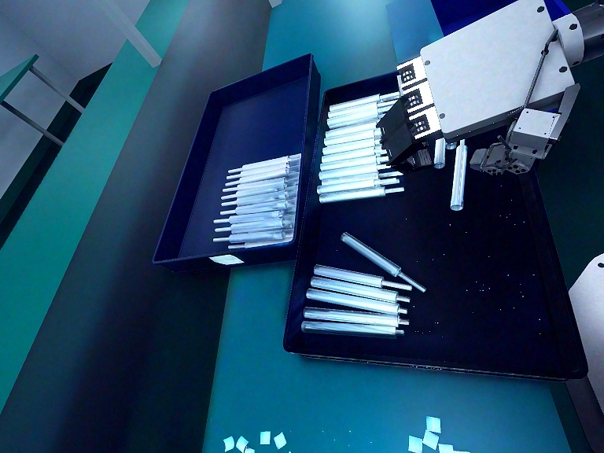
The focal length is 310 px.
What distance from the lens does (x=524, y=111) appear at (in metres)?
0.263

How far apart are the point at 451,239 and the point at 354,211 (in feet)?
0.526

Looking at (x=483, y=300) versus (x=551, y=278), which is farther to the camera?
(x=483, y=300)

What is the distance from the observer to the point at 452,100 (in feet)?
0.980

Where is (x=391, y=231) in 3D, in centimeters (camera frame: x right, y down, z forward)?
(14.0, 0.8, 49.4)

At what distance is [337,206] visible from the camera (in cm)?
56.2

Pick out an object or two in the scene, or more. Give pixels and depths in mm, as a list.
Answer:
- long tube [458,182]: 471 mm
- whitish cylinders [271,181]: 603 mm
- long whitish cylinder [332,271]: 483 mm

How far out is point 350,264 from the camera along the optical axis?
494 millimetres

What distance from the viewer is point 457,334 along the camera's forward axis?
387mm

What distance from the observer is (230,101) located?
2.932ft

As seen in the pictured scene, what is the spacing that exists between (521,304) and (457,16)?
137.9 centimetres

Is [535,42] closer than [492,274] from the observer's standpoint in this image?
Yes

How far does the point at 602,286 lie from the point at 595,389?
0.738ft

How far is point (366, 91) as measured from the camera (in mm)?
647

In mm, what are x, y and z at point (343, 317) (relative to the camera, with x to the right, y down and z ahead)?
(58, 127, 441)

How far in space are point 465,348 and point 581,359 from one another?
109 mm

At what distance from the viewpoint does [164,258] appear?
0.638m

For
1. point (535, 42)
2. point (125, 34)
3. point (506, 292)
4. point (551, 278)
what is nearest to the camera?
point (535, 42)
